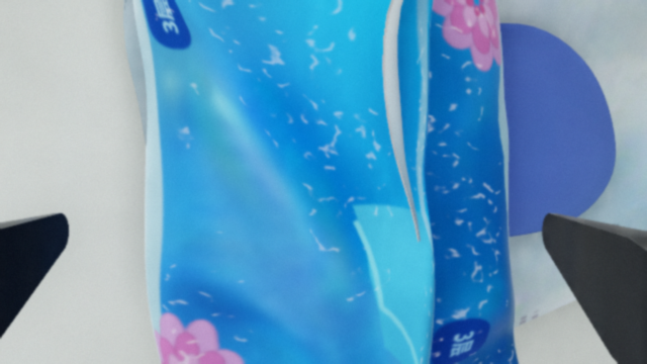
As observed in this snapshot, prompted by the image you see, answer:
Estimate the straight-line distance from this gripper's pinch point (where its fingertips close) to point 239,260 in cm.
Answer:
2.1

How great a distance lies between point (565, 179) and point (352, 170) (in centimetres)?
11.6

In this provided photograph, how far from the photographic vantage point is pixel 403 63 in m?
0.123

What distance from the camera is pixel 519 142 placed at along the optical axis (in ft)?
0.651

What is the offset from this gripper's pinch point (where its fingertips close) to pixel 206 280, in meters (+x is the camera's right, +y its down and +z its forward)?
(-0.026, 0.018, 0.011)

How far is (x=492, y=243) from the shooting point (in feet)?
0.550

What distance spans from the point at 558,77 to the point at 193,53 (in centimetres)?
12.6

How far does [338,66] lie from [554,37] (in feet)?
0.313

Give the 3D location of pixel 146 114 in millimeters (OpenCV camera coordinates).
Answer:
(-44, -17, 147)

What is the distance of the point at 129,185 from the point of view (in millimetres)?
175

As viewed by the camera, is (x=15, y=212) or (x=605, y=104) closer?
(x=15, y=212)

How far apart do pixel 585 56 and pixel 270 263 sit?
0.464 ft

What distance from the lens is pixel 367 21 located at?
127 mm

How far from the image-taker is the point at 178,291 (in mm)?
149

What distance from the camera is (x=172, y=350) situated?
151mm

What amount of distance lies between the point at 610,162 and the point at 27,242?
0.635 feet

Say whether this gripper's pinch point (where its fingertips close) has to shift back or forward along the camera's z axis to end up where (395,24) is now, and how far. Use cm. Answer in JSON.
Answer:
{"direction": "back", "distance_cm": 2.4}

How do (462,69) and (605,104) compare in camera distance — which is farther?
(605,104)

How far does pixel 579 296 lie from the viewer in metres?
0.107

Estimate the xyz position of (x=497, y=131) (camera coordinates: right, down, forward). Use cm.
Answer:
(5.1, -1.5, 17.0)

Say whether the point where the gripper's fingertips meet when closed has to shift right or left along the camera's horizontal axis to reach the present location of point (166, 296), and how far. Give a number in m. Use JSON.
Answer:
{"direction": "left", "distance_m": 0.036}

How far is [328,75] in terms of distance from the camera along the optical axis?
0.130 meters

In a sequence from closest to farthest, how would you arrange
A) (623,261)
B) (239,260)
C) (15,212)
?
(623,261) → (239,260) → (15,212)

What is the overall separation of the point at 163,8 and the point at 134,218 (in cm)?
7.4

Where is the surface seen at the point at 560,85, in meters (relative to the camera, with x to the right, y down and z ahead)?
(0.080, -0.032, 0.197)

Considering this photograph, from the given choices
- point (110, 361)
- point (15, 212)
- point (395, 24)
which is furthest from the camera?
point (110, 361)

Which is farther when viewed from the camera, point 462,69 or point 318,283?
point 462,69
